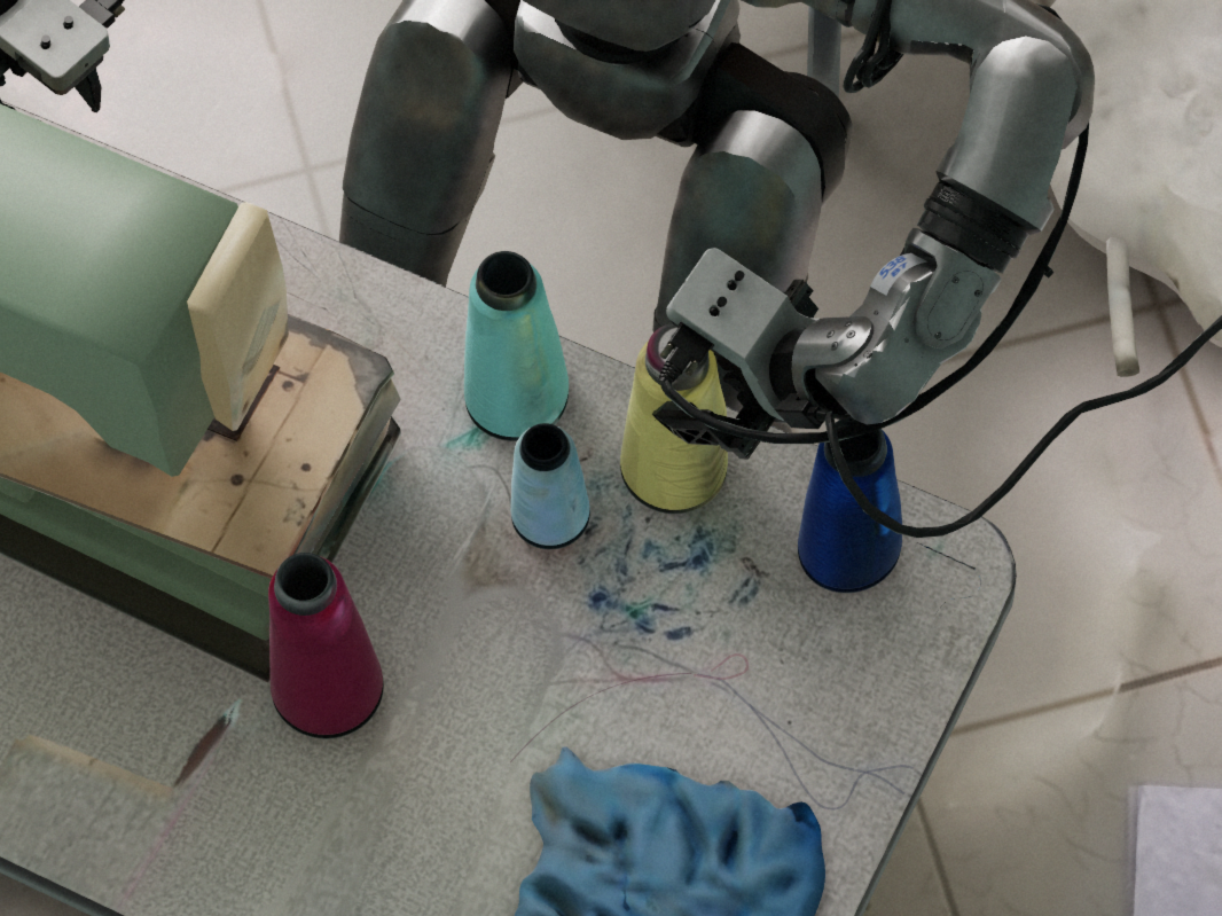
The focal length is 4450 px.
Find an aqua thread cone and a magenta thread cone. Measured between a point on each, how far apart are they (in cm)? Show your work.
Aqua thread cone: pixel (502, 291), depth ~ 279.9 cm
Magenta thread cone: pixel (307, 687), depth ~ 273.9 cm
Gap across the image ~ 27.3 cm
Depth gap = 279.9 - 273.9 = 6.0 cm
Straight-line distance = sqrt(gap across the image**2 + depth gap**2) = sqrt(27.3**2 + 6.0**2) = 28.0 cm
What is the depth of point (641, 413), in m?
2.757
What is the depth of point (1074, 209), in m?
3.607
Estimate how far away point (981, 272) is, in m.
2.562
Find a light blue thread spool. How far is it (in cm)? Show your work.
Location: (548, 447)
Edge pixels: (511, 490), (584, 481)
Apparent size = sqrt((584 - 511)**2 + (490 - 481)**2) = 74 px
Real size ~ 4.6 cm
Depth = focal length * real size / apparent size = 4450 * 4.6 / 74 = 276.6 cm
